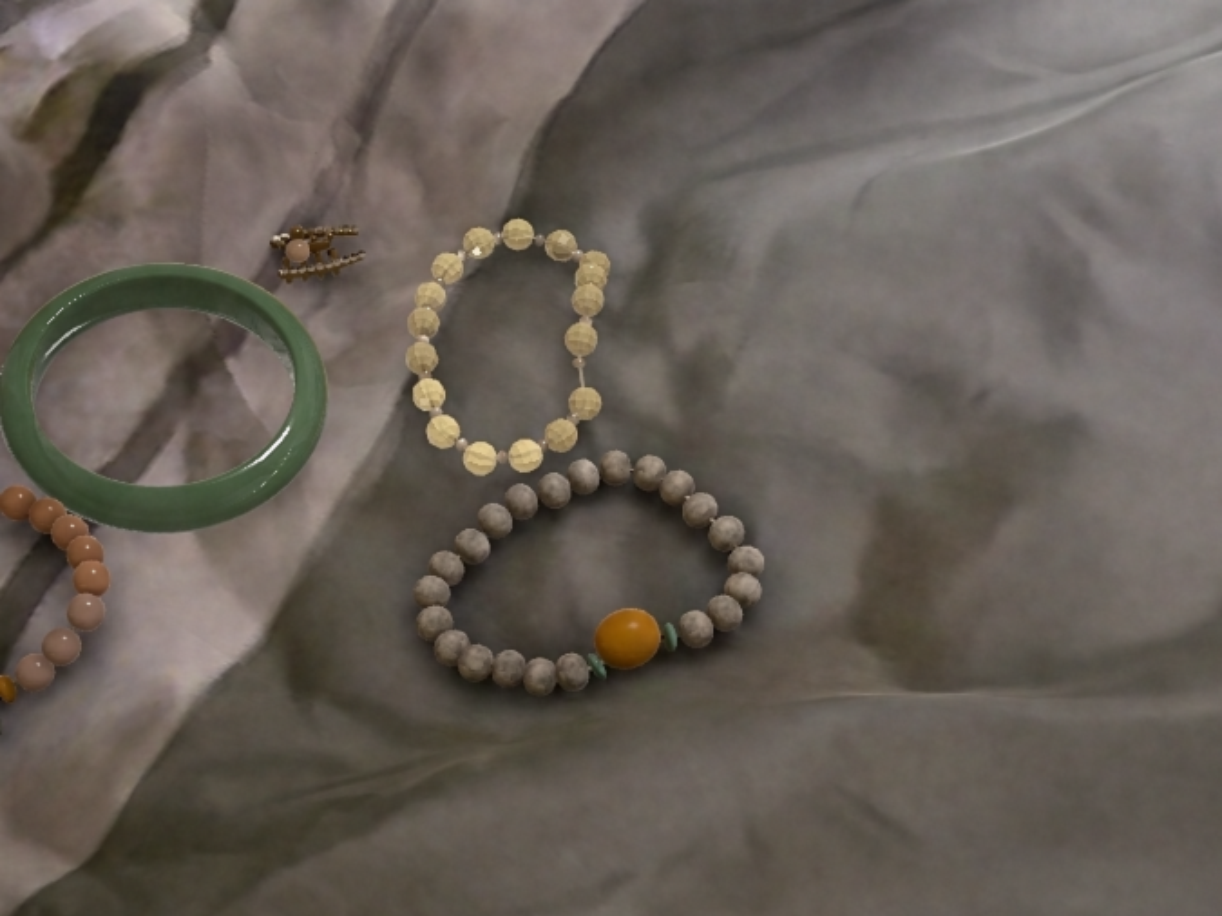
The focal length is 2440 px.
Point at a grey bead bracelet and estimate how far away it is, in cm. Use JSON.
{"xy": [625, 648], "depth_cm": 52.5}
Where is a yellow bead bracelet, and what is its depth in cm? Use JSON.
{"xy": [556, 243], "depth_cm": 60.1}
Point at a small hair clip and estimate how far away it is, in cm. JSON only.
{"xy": [294, 238], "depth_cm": 60.9}
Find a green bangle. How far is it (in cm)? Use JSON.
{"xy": [223, 297], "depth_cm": 58.5}
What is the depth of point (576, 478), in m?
0.56
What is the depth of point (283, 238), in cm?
61.3
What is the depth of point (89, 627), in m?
0.53
